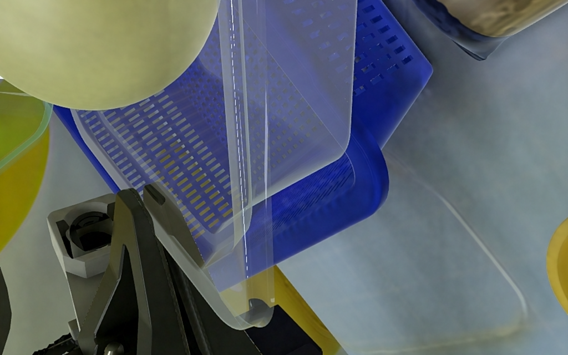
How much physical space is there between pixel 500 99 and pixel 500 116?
11 millimetres

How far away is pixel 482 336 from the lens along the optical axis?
43.3 cm

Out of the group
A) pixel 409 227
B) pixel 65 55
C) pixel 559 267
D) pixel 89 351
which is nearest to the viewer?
pixel 65 55

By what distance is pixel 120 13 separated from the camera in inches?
4.89

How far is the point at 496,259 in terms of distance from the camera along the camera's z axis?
1.243 feet

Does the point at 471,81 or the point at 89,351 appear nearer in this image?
the point at 89,351

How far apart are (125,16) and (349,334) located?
516 millimetres

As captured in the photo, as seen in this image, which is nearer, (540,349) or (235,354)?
(235,354)

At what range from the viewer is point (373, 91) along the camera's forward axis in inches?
11.23

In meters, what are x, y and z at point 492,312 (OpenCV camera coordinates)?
(0.150, 0.097, 0.410)

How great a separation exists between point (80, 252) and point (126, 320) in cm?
6.3

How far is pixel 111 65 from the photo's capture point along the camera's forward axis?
0.13 m

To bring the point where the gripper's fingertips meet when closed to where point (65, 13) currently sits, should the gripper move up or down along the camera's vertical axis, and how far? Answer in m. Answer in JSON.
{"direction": "up", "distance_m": 0.050}

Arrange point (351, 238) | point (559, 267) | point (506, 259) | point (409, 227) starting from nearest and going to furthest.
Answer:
point (559, 267), point (506, 259), point (409, 227), point (351, 238)

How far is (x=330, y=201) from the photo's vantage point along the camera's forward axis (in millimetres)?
288

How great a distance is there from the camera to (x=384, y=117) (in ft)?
0.92

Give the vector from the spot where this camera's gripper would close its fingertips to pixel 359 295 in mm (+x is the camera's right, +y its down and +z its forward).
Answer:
(65, 96, 448)

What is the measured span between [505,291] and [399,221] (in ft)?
0.29

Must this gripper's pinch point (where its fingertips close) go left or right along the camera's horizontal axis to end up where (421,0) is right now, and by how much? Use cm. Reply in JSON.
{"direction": "right", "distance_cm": 5.8}

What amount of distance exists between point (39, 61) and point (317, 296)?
1.638 feet

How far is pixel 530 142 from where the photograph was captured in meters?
0.31

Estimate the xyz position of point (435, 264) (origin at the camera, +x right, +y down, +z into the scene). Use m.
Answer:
(0.114, 0.065, 0.428)

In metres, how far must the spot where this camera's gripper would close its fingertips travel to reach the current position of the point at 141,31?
0.08

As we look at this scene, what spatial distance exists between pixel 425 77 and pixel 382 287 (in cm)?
23.5

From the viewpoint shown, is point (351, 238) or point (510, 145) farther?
point (351, 238)

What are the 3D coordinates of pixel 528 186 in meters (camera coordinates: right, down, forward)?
(0.142, 0.005, 0.329)

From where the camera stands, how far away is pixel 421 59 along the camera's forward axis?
32.4 cm
